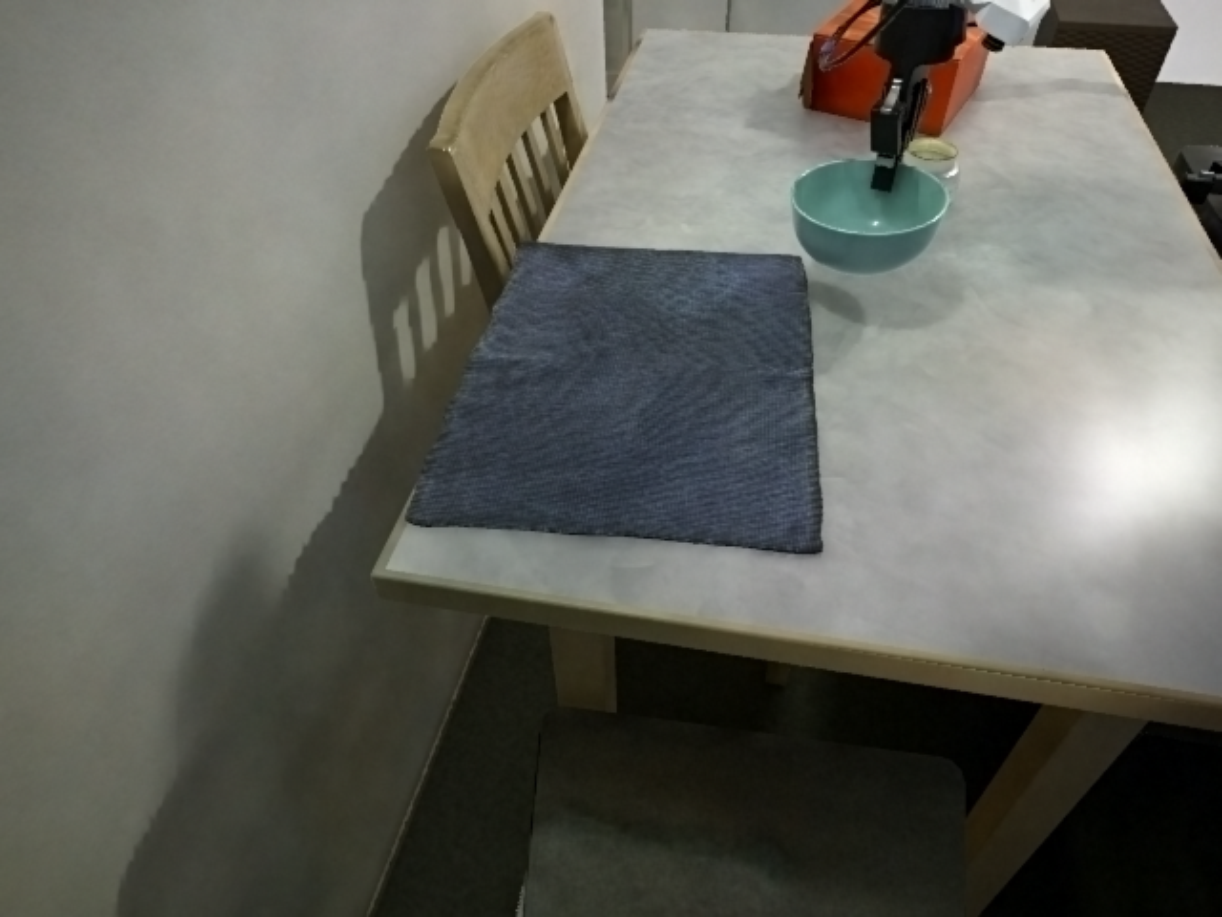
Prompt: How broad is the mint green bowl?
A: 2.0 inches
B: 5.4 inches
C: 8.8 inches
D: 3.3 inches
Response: B: 5.4 inches

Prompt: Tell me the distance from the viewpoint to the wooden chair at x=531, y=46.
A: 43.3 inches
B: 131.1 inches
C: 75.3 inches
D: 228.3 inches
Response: A: 43.3 inches

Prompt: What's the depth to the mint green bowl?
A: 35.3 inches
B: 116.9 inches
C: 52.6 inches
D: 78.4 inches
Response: A: 35.3 inches

